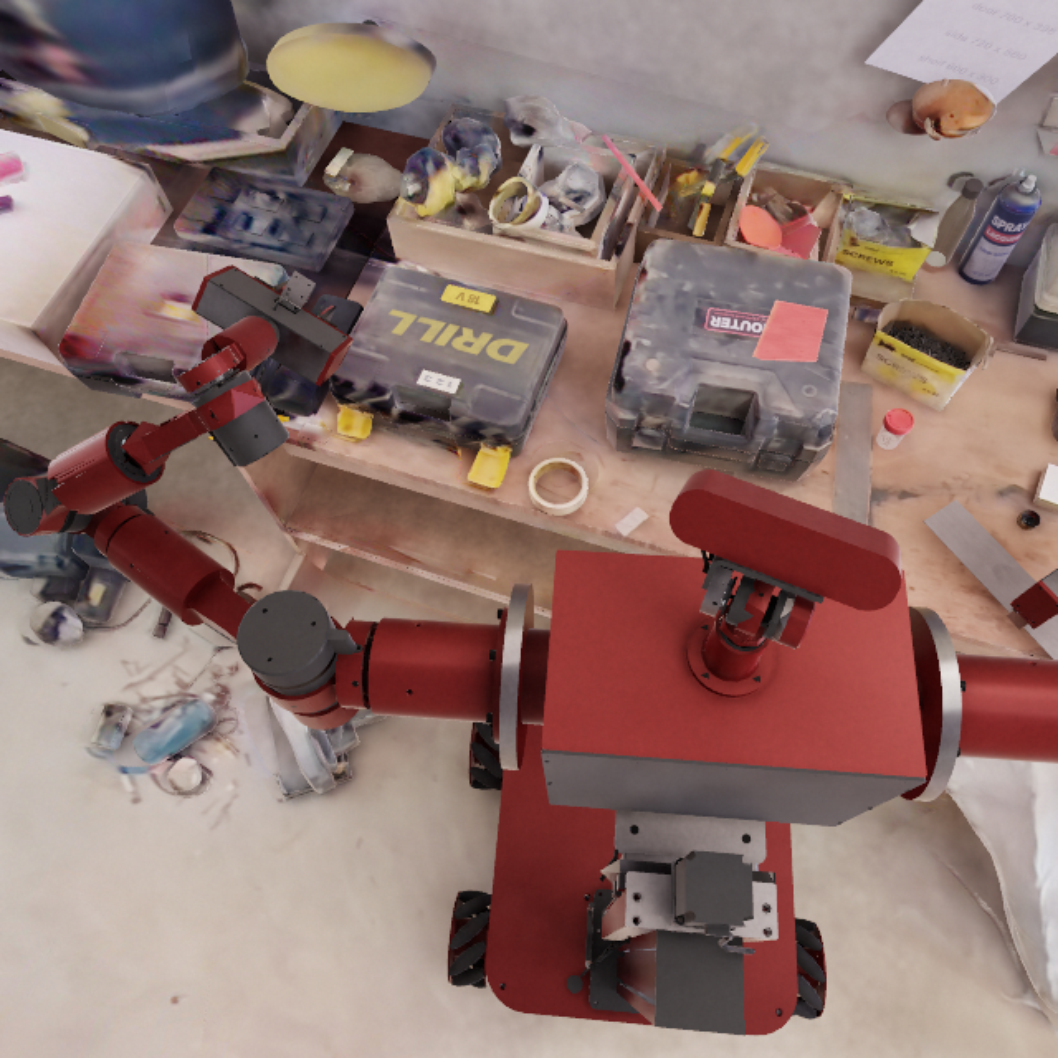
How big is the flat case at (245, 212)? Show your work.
Real size: about 30.3 cm
Opposite edges: (190, 199), (340, 236)
Size in the image = sqrt((340 - 190)^2 + (236 - 199)^2) = 154 px
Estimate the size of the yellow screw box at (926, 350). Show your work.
Real size: about 16.1 cm
Opposite edges: (876, 325), (971, 373)
Size in the image = sqrt((971 - 876)^2 + (373 - 325)^2) = 106 px
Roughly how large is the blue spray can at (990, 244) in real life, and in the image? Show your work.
Real size: about 20.7 cm
Opposite edges: (967, 282), (1034, 175)
Size in the image = sqrt((1034 - 967)^2 + (282 - 175)^2) = 126 px
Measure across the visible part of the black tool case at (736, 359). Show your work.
Real size: about 31.9 cm
Opposite edges: (619, 340), (839, 377)
Size in the image = sqrt((839 - 619)^2 + (377 - 340)^2) = 223 px
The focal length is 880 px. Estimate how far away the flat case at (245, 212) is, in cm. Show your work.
Distance from the camera = focal length * real size / size in the image = 880 * 30.3 / 154 = 173.1 cm
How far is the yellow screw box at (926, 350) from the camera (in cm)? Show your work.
Distance from the camera = focal length * real size / size in the image = 880 * 16.1 / 106 = 133.7 cm
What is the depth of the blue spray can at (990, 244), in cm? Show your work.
Distance from the camera = focal length * real size / size in the image = 880 * 20.7 / 126 = 144.6 cm
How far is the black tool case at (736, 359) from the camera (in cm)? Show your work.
Distance from the camera = focal length * real size / size in the image = 880 * 31.9 / 223 = 125.9 cm
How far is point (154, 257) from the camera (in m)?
1.502
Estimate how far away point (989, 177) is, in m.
1.416
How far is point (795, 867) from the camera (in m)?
1.895
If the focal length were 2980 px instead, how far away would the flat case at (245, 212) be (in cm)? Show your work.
Distance from the camera = focal length * real size / size in the image = 2980 * 30.3 / 154 = 586.3 cm
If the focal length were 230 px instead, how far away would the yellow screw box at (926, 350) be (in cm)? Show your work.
Distance from the camera = focal length * real size / size in the image = 230 * 16.1 / 106 = 34.9 cm
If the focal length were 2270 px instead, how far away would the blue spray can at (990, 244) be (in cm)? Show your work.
Distance from the camera = focal length * real size / size in the image = 2270 * 20.7 / 126 = 372.9 cm
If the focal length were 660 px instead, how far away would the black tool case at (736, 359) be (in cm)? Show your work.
Distance from the camera = focal length * real size / size in the image = 660 * 31.9 / 223 = 94.4 cm
